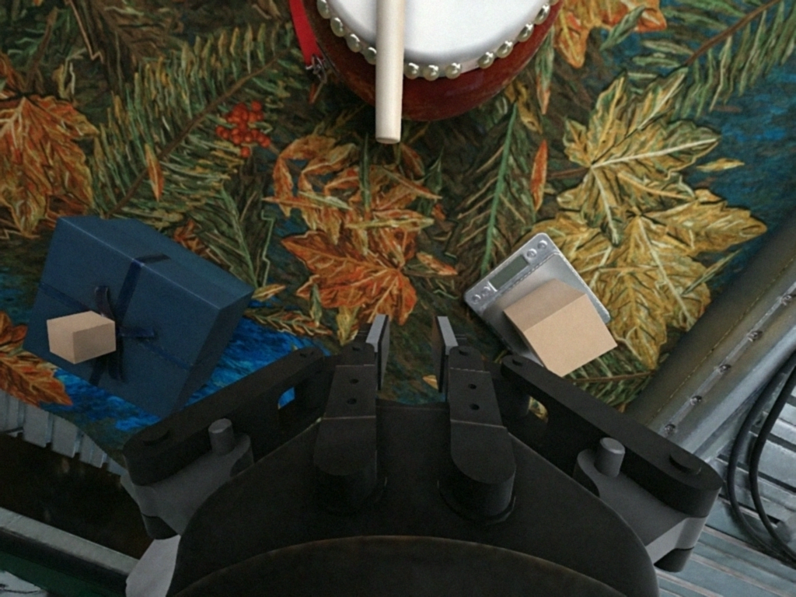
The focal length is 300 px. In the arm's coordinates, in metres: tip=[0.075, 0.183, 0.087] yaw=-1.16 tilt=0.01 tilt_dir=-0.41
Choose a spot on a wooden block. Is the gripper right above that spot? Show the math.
Wooden block: at (573, 318)
Where the gripper would land: (410, 267)
Offset right in the picture ≈ 0.141 m
Offset up in the picture ≈ -0.024 m
Picture right, in the arm's axes = (cos(yaw), sin(yaw)) = (cos(-1.16), sin(-1.16)) = (0.399, -0.917)
Picture up, in the arm's axes = (-sin(yaw), cos(yaw)) = (0.917, 0.399)
Move = offset right * picture right + offset up * picture up = 0.141 * (0.399, -0.917) + (-0.024) * (0.917, 0.399) = (0.034, -0.139) m
New position = tip + move = (0.075, 0.183) + (0.034, -0.139) = (0.109, 0.044) m
Length of the move = sqrt(0.034^2 + (-0.139)^2) = 0.143 m
Lined up (within 0.02 m)? 0.143 >= 0.02, so no
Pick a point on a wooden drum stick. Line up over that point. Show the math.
Wooden drum stick: at (392, 48)
Where the gripper would land: (410, 267)
Offset right in the picture ≈ -0.014 m
Offset up in the picture ≈ 0.146 m
Picture right, in the arm's axes = (cos(yaw), sin(yaw)) = (cos(-1.16), sin(-1.16)) = (0.399, -0.917)
Picture up, in the arm's axes = (-sin(yaw), cos(yaw)) = (0.917, 0.399)
Move = offset right * picture right + offset up * picture up = -0.014 * (0.399, -0.917) + 0.146 * (0.917, 0.399) = (0.128, 0.071) m
New position = tip + move = (0.075, 0.183) + (0.128, 0.071) = (0.203, 0.254) m
Length of the move = sqrt(0.128^2 + 0.071^2) = 0.146 m
Already lined up (within 0.02 m)? 0.146 >= 0.02, so no
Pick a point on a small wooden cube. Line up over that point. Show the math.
Small wooden cube: at (93, 331)
Where the gripper would land: (410, 267)
Offset right in the picture ≈ -0.269 m
Offset up in the picture ≈ -0.044 m
Picture right, in the arm's axes = (cos(yaw), sin(yaw)) = (cos(-1.16), sin(-1.16)) = (0.399, -0.917)
Picture up, in the arm's axes = (-sin(yaw), cos(yaw)) = (0.917, 0.399)
Move = offset right * picture right + offset up * picture up = -0.269 * (0.399, -0.917) + (-0.044) * (0.917, 0.399) = (-0.148, 0.229) m
New position = tip + move = (0.075, 0.183) + (-0.148, 0.229) = (-0.073, 0.412) m
Length of the move = sqrt((-0.148)^2 + 0.229^2) = 0.273 m
Already lined up (within 0.02 m)? 0.273 >= 0.02, so no
